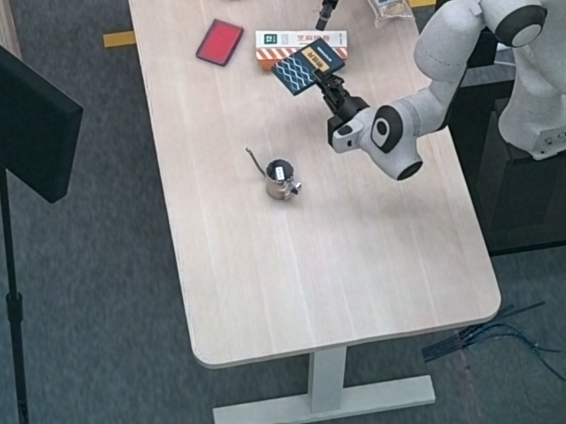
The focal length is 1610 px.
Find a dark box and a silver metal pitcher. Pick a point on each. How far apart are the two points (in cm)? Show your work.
Dark box: pixel (296, 73), depth ~ 371.2 cm
Silver metal pitcher: pixel (273, 190), depth ~ 372.7 cm
Offset in the image plane ~ 27.6 cm
Depth offset = 372.7 - 371.2 = 1.5 cm
Total distance = sqrt(offset in the image plane**2 + depth offset**2) = sqrt(27.6**2 + 1.5**2) = 27.6 cm
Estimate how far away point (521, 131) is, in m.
3.754
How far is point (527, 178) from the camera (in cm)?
389.4
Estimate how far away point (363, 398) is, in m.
4.194
